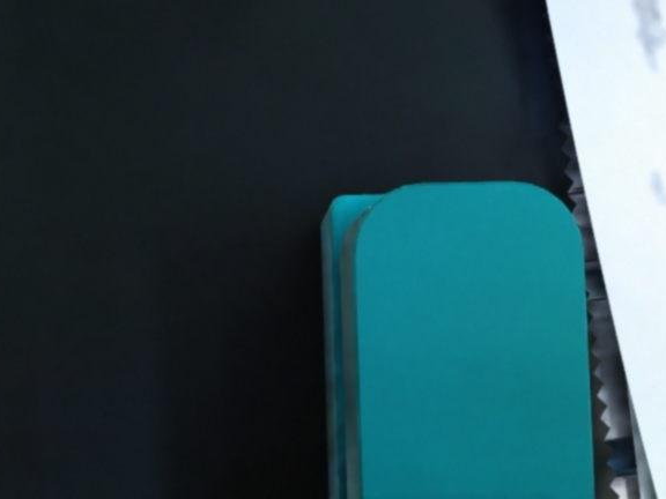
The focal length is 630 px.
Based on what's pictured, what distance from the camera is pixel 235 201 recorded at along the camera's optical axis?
0.433ft

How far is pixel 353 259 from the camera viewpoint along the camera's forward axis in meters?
0.076

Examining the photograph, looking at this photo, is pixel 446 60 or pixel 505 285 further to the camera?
pixel 446 60

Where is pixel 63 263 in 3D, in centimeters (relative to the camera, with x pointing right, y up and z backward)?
(-5.4, -0.3, -12.9)

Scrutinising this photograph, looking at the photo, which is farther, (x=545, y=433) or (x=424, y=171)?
(x=424, y=171)

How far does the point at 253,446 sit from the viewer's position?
0.130 meters

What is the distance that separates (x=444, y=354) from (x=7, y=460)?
0.097 m

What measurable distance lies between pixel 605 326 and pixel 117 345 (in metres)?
0.105

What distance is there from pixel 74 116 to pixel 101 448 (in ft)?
0.221

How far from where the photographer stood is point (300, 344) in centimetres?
13.2

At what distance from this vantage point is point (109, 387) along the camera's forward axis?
129 millimetres

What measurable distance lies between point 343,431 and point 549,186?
0.075 m

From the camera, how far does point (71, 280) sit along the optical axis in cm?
12.9

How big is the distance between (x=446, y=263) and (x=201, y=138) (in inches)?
2.91

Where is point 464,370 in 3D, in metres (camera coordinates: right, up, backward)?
(0.016, -0.015, -0.076)

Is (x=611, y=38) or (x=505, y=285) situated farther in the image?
(x=611, y=38)

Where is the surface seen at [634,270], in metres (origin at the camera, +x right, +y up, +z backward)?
(0.064, -0.005, -0.132)

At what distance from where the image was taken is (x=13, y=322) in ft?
0.419

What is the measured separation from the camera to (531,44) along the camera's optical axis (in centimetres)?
13.9

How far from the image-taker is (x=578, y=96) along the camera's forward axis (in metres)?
0.130

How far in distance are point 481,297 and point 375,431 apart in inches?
0.81
